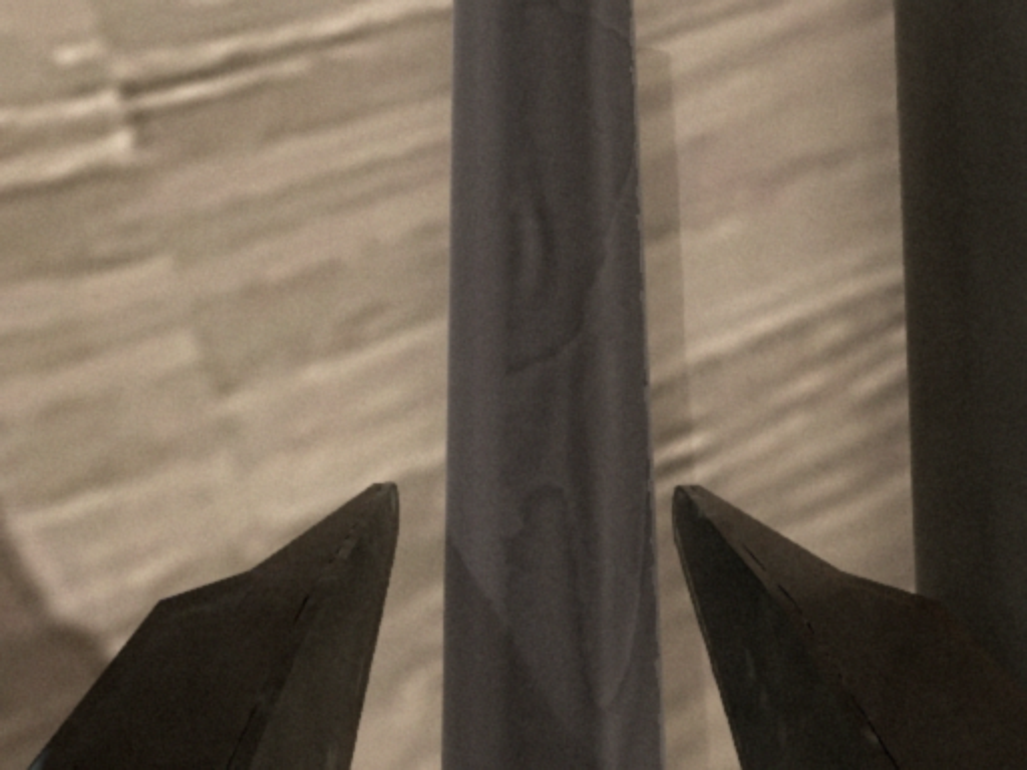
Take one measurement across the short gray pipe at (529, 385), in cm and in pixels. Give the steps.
Real size ~ 2.5 cm
Edge pixels: (447, 385), (649, 385)
Size in pixels = 649 - 447 = 202 px
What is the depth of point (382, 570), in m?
0.077
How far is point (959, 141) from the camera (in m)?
0.092
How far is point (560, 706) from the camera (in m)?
0.073
